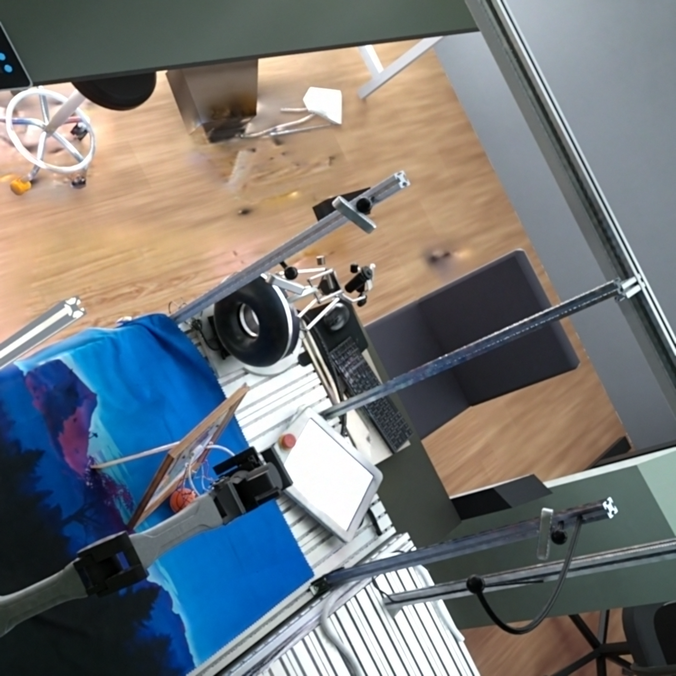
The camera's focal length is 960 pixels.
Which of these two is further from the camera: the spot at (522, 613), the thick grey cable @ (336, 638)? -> the spot at (522, 613)
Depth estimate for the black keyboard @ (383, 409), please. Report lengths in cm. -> 278 cm
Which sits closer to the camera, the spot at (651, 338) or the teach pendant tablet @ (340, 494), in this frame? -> the spot at (651, 338)
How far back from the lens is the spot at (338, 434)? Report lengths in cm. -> 259 cm
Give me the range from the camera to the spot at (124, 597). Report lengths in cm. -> 211 cm
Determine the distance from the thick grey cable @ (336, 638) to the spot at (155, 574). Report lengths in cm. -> 47 cm
